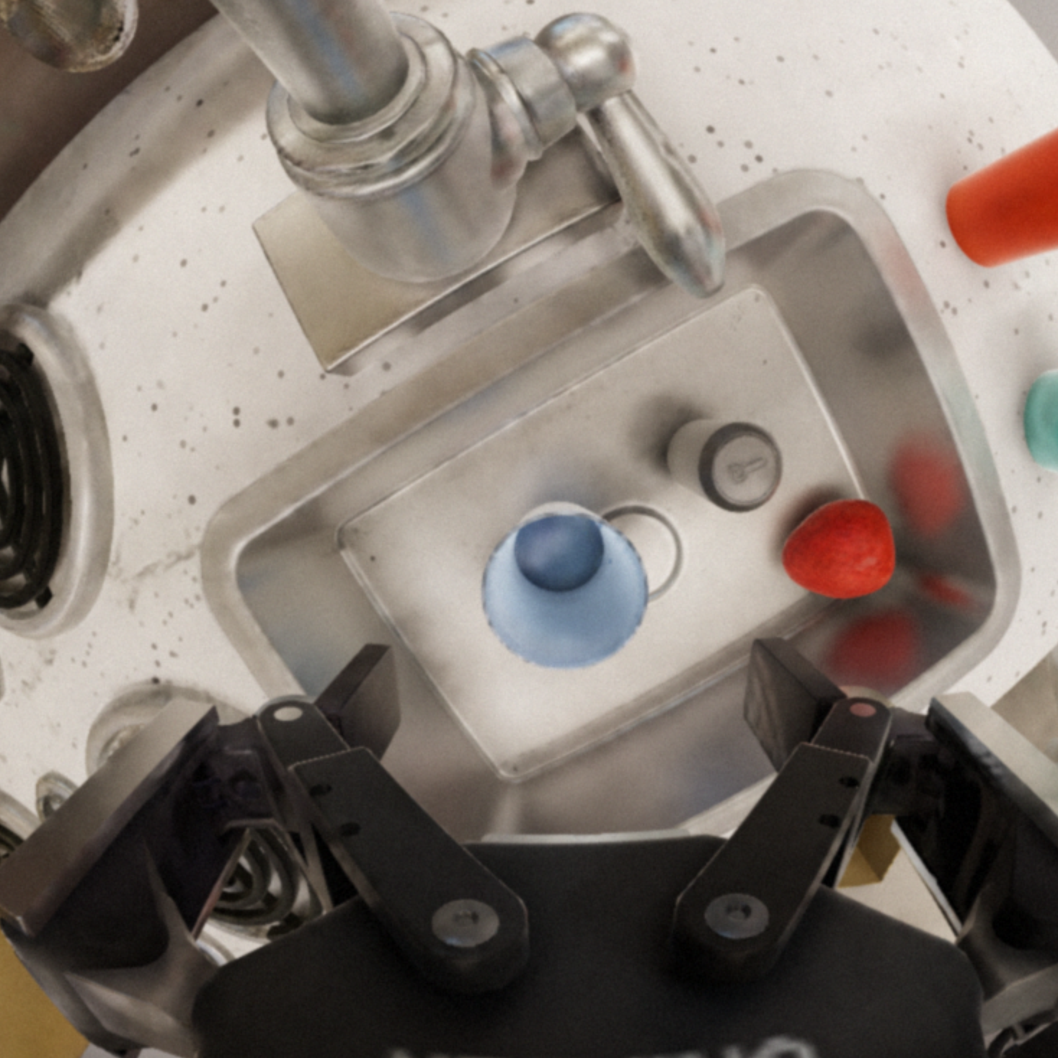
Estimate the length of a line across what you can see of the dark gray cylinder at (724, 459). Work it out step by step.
Physical span ≈ 2.7 cm
Opposite edges: (722, 508), (727, 421)
Span in pixels = √((727 − 722)² + (508 − 421)²) = 87 px
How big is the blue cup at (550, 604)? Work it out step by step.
Physical span ≈ 4.9 cm
Opposite edges: (507, 648), (622, 533)
Span in pixels = √((622 − 507)² + (648 − 533)²) = 163 px
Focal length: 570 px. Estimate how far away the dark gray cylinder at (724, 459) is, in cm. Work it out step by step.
Depth = focal length × physical span / span in pixels = 570 × 2.7 / 87 = 17.7 cm
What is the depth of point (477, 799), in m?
0.21
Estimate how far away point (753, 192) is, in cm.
14.7
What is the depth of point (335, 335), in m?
0.13
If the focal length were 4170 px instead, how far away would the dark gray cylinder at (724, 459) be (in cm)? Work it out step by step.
Depth = focal length × physical span / span in pixels = 4170 × 2.7 / 87 = 129.4 cm
